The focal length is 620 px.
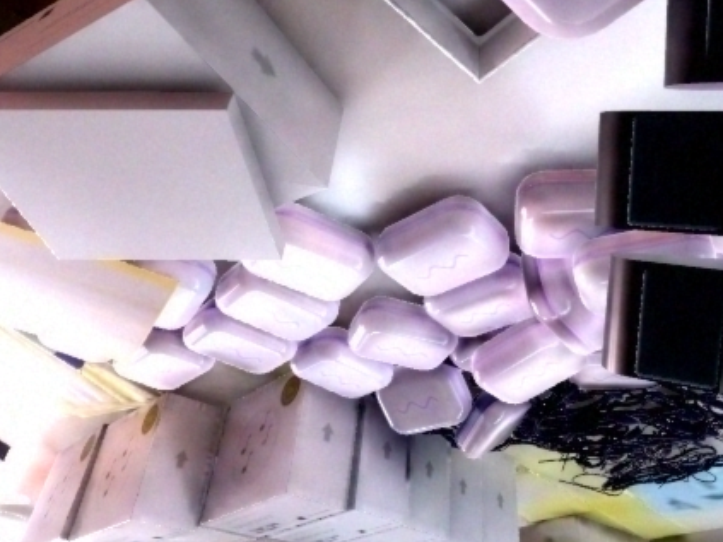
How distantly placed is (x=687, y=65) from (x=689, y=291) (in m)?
0.048

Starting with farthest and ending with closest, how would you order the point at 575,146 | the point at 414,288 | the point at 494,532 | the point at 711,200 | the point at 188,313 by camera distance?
1. the point at 494,532
2. the point at 188,313
3. the point at 414,288
4. the point at 575,146
5. the point at 711,200

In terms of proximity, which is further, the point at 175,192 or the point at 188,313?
the point at 188,313

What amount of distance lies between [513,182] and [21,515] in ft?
2.548

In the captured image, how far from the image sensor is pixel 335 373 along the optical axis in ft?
1.336

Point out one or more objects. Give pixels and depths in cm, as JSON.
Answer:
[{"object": "white box lid", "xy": [36, 146], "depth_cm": 21.9}]

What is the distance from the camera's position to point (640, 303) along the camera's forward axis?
0.119 metres

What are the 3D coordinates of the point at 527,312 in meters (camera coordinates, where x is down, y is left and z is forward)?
(0.022, -0.091, 0.329)

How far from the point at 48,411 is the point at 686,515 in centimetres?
64.8

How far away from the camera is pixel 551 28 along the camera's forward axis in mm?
123

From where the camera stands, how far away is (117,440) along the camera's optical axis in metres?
0.533

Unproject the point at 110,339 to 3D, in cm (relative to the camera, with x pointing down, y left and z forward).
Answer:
(3.7, 14.1, 38.9)

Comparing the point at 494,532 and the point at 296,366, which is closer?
the point at 296,366

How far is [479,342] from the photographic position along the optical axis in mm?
367

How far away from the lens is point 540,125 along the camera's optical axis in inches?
10.00

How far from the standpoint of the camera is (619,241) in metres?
0.258

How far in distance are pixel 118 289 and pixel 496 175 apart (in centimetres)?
20.4

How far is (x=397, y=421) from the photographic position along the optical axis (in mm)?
435
